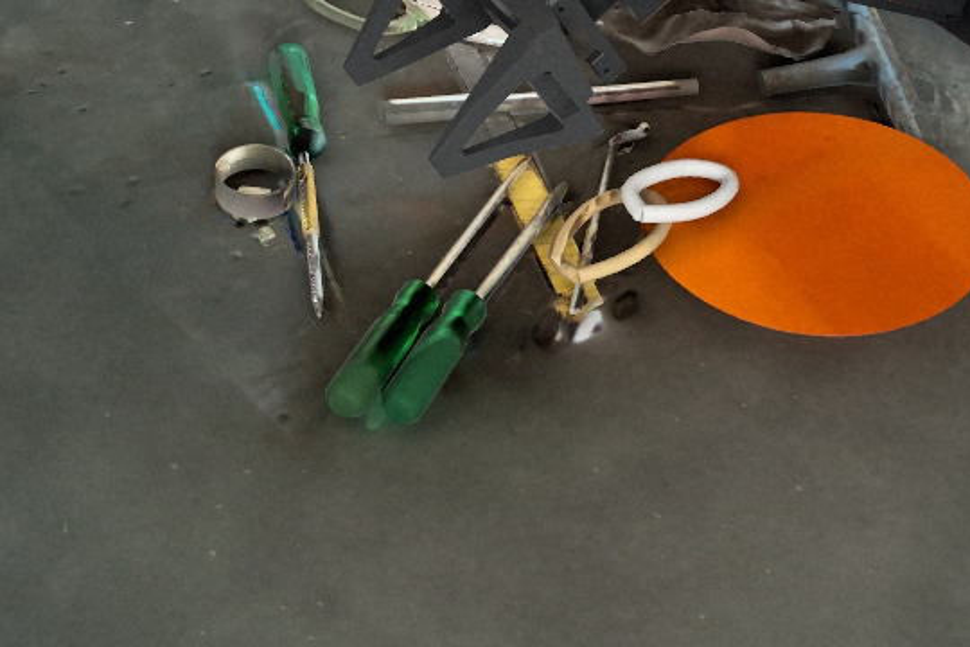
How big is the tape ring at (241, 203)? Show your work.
Actual span ≈ 4.6 cm
Edge pixels: (215, 183), (296, 183)
Apparent span = 296 − 215 = 81 px
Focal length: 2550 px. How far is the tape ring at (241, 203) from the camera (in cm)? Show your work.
Depth = focal length × actual span ÷ apparent span = 2550 × 4.6 ÷ 81 = 144.8 cm
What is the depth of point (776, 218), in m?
1.455
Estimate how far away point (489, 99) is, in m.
1.178
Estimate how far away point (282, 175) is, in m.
1.499
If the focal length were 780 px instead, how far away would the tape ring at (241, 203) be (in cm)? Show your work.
Depth = focal length × actual span ÷ apparent span = 780 × 4.6 ÷ 81 = 44.3 cm
